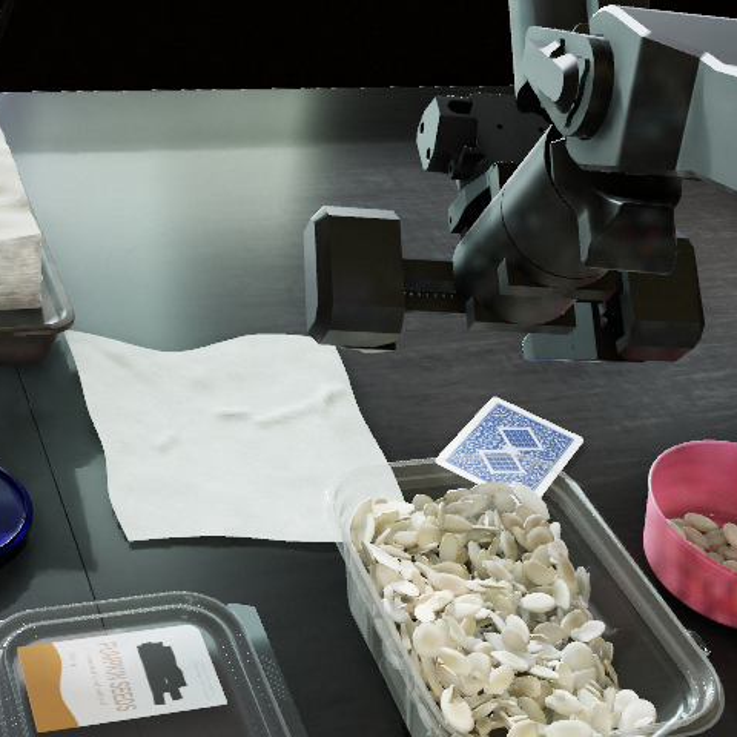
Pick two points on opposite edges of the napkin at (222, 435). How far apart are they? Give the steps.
Physical size ~ 16.5 cm
Edges: (98, 435), (374, 437)
Size in the image = sqrt((374 - 98)**2 + (437 - 435)**2) = 276 px
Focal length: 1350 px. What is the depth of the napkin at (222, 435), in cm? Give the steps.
Distance from the camera = focal length * physical size / size in the image = 1350 * 16.5 / 276 = 80.7 cm
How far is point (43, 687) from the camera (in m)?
0.620
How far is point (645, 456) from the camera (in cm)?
83.8
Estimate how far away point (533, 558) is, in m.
0.680
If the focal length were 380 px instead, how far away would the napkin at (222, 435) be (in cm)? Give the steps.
Distance from the camera = focal length * physical size / size in the image = 380 * 16.5 / 276 = 22.7 cm
